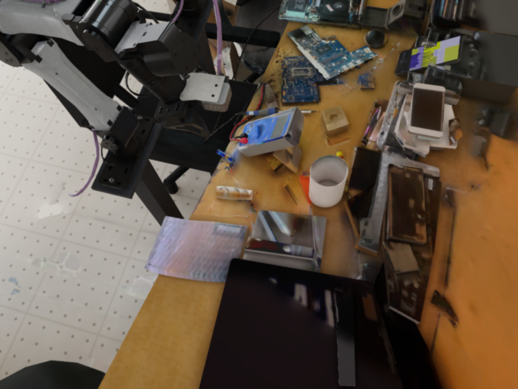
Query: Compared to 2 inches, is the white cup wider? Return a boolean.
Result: True
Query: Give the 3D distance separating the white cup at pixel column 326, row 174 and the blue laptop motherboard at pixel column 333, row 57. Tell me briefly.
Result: About 14.3 inches apart.
